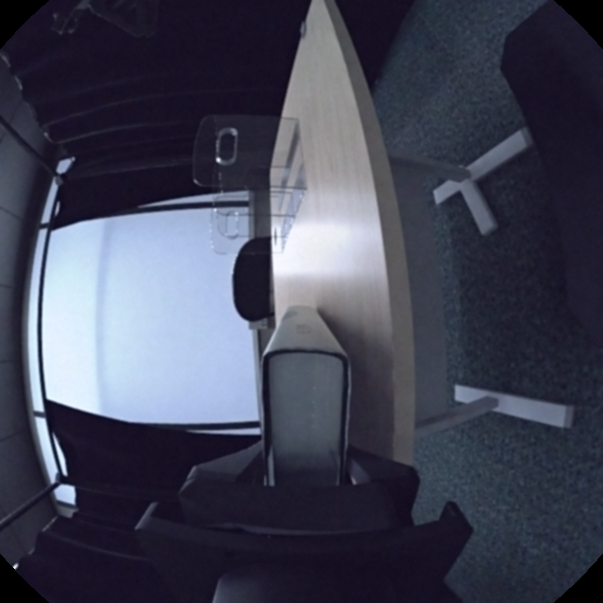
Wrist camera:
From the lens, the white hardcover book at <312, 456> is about 114 mm away.
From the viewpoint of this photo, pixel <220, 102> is 1273 mm away.
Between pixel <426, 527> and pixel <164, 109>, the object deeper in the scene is pixel <164, 109>.
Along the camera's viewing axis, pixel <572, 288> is 272 mm out.
